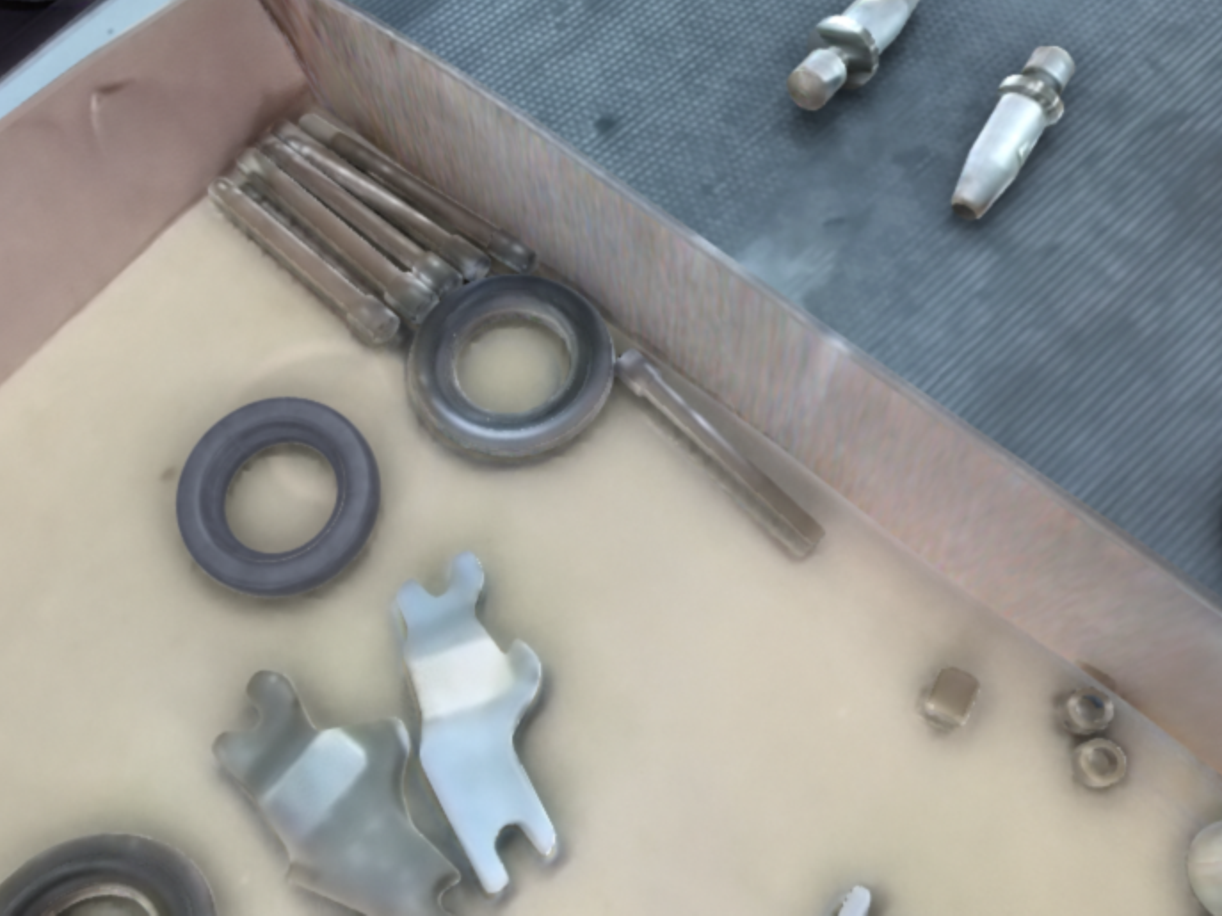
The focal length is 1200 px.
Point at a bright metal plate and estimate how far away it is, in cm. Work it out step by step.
Pixel: (477, 726)
Endpoints: (455, 556), (507, 883)
Size in pixels = √((507 - 455)² + (883 - 556)²) = 331 px
Actual size ≈ 6.4 cm
Distance from the camera = focal length × actual size / size in pixels = 1200 × 6.4 / 331 = 23.2 cm
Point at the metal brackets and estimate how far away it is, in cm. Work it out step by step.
Pixel: (353, 843)
Endpoints: (281, 840), (407, 761)
Size in pixels = √((407 - 281)² + (840 - 761)²) = 149 px
Actual size ≈ 2.8 cm
Distance from the camera = focal length × actual size / size in pixels = 1200 × 2.8 / 149 = 22.6 cm
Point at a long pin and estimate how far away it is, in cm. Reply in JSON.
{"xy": [374, 328], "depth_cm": 27.1}
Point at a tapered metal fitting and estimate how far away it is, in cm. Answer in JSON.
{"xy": [881, 20], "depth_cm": 28.3}
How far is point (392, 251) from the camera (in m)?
0.28
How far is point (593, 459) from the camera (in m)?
0.26
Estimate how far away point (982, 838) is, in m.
0.23
